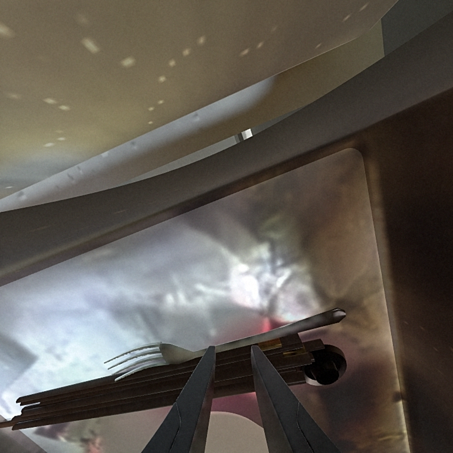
- lateral offset of the silver fork @ x=170, y=352 from the gripper fingers?
- left 0.046 meters
- lateral offset of the spot at pixel x=390, y=322 from the gripper fingers?
- right 0.122 meters
- lateral offset of the spot at pixel x=103, y=380 from the gripper fingers?
- left 0.104 meters
- lateral offset of the spot at pixel x=128, y=371 from the gripper fingers?
- left 0.084 meters
